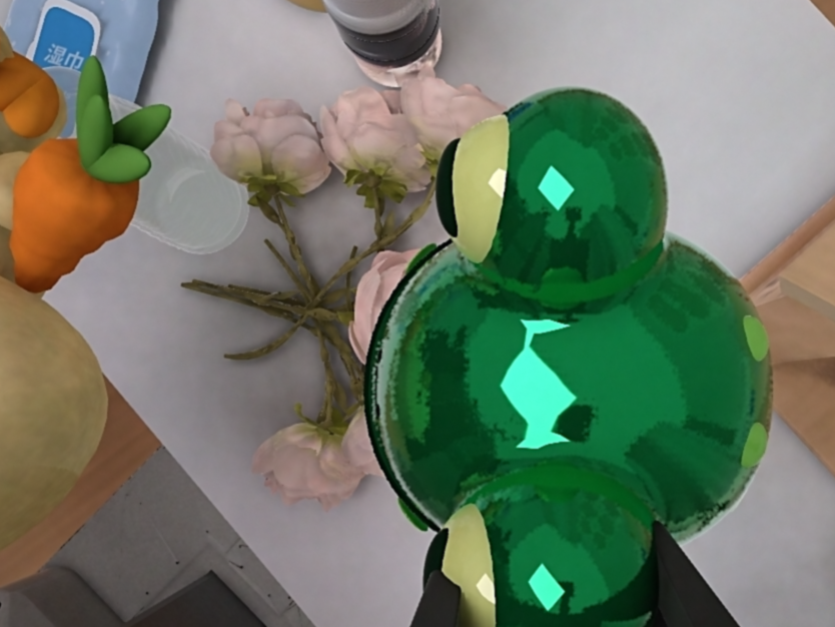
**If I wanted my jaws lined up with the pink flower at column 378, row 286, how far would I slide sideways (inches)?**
3.3in left

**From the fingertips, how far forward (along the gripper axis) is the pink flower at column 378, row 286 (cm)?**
roughly 26.1cm

